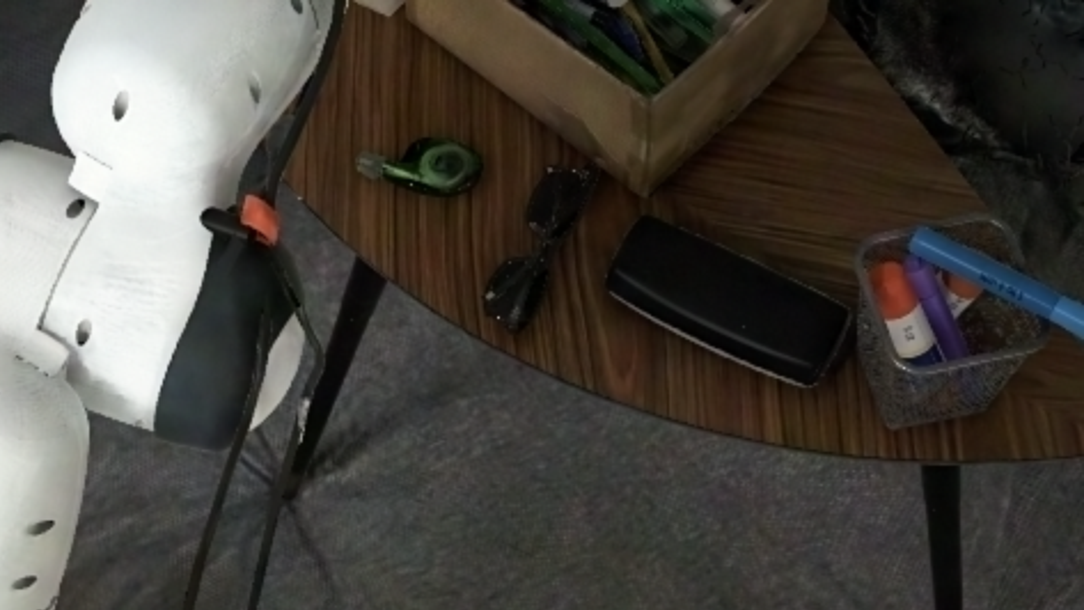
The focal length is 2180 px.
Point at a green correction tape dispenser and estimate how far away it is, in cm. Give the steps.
Location: (436, 175)
Endpoints: (358, 167), (482, 167)
Size in the image = 482 - 358 = 124 px
Actual size ≈ 8.6 cm
Depth = focal length * actual size / size in the image = 2180 * 8.6 / 124 = 151.2 cm
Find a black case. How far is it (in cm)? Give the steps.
Location: (810, 329)
Endpoints: (616, 251), (836, 353)
Size in the image = sqrt((836 - 616)^2 + (353 - 251)^2) = 242 px
Actual size ≈ 15.5 cm
Depth = focal length * actual size / size in the image = 2180 * 15.5 / 242 = 139.6 cm
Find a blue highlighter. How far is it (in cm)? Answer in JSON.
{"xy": [991, 274], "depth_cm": 129.0}
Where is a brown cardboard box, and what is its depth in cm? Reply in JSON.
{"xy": [537, 60], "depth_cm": 145.5}
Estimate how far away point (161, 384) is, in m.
1.012
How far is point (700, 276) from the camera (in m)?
1.407
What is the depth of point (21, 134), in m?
2.076
